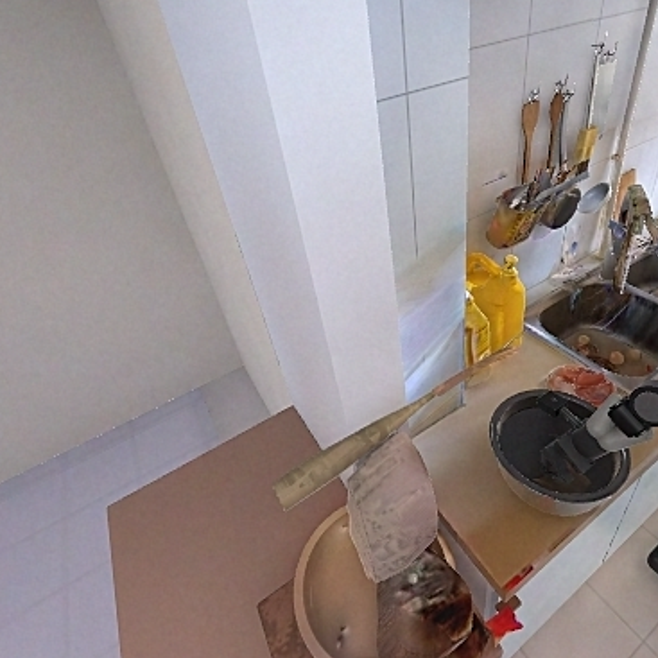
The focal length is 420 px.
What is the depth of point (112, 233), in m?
1.745
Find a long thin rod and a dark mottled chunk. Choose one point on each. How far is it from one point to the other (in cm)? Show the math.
Long thin rod: at (368, 438), depth ≈ 69.7 cm
Dark mottled chunk: at (425, 590), depth ≈ 71.8 cm
Gap across the image ≈ 28.5 cm
Depth gap = 71.8 − 69.7 = 2.1 cm
Total distance = √(gap across the image² + depth gap²) = √(28.5² + 2.1²) = 28.6 cm
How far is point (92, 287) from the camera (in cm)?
179.4
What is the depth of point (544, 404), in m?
0.809
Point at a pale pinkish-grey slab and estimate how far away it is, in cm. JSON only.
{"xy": [407, 529], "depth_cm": 66.8}
